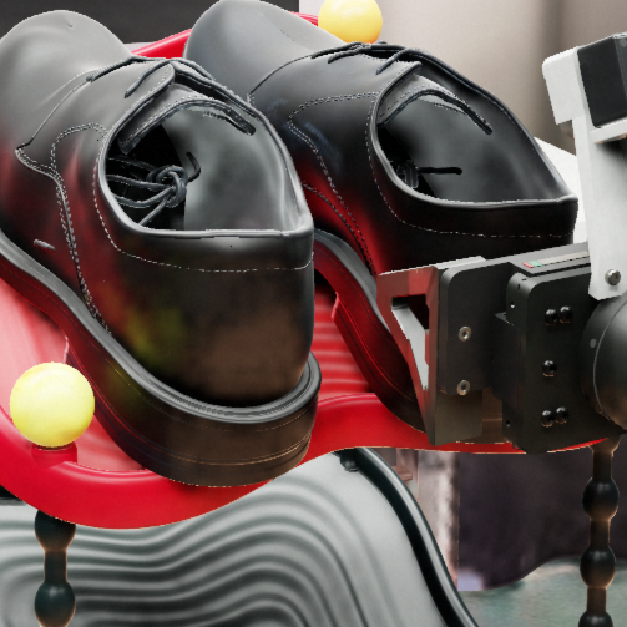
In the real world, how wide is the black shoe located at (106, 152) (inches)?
Measured across, the black shoe located at (106, 152) comes to 4.4 inches.
